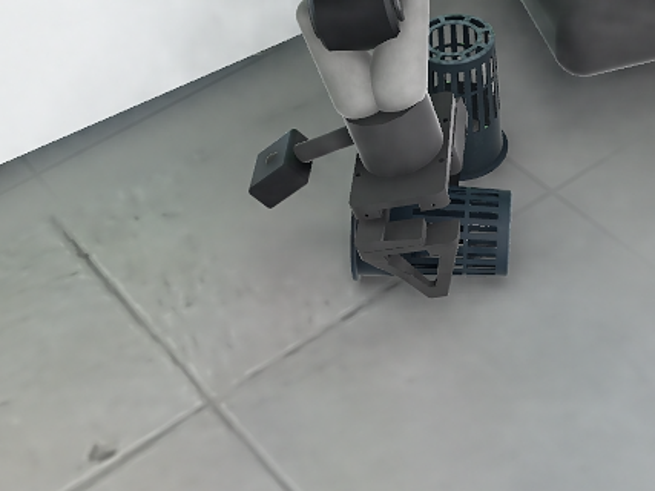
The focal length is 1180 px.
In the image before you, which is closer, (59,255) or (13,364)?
(13,364)

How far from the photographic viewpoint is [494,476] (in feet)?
2.461

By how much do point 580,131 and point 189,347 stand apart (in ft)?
1.194

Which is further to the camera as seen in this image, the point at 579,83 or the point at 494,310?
the point at 579,83

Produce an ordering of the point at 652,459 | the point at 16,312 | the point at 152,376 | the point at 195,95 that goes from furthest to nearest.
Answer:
the point at 195,95 > the point at 16,312 > the point at 152,376 > the point at 652,459

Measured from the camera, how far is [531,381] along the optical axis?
2.616 ft

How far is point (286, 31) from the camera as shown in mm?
1045

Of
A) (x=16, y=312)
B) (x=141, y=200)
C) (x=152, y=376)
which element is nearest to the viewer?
(x=152, y=376)

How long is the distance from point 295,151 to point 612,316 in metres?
0.249

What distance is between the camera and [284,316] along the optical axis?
2.830 feet

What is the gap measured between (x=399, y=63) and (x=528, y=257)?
213mm

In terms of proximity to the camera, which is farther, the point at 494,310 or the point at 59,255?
the point at 59,255

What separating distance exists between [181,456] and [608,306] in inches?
12.34

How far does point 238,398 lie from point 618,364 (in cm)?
25.9

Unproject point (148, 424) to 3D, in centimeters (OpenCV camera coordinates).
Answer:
(-12.3, 12.3, 81.0)

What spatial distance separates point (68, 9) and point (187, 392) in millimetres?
317

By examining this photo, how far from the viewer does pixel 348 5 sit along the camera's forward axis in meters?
0.722

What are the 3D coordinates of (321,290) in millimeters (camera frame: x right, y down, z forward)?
(-5, 33, 876)

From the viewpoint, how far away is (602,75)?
1.007 m

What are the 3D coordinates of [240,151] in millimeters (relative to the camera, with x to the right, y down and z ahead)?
(-74, -79, 996)

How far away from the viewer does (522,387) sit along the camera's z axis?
795 mm

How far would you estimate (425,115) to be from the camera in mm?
758

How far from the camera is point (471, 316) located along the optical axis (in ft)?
2.763
